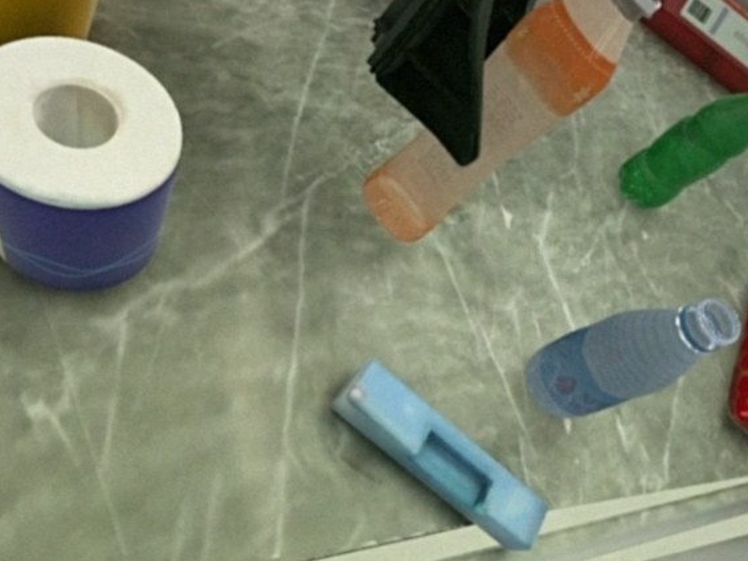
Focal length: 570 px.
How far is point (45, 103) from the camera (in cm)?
29.4
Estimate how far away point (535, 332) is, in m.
0.502
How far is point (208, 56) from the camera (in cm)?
47.3
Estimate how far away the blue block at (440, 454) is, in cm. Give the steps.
Physical size ~ 17.2 cm
Opposite edges: (348, 379), (538, 534)
Size in the image = sqrt((538 - 348)**2 + (534 - 379)**2) = 245 px
Depth = focal length * physical size / size in the image = 570 * 17.2 / 245 = 40.0 cm
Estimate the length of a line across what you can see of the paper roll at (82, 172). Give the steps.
Physical size ~ 14.1 cm
Opposite edges: (40, 37), (118, 284)
Size in the image = sqrt((118 - 40)**2 + (284 - 37)**2) = 259 px
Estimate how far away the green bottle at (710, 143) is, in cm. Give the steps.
Physical size ~ 5.7 cm
Opposite edges: (691, 115), (725, 165)
Size in the image = sqrt((725 - 691)**2 + (165 - 115)**2) = 60 px
Depth = focal length * physical size / size in the image = 570 * 5.7 / 60 = 54.1 cm
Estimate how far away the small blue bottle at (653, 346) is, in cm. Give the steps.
Physical size ~ 15.1 cm
Opposite edges: (528, 389), (738, 318)
Size in the image = sqrt((738 - 528)**2 + (389 - 318)**2) = 222 px
Depth = focal length * physical size / size in the image = 570 * 15.1 / 222 = 38.8 cm
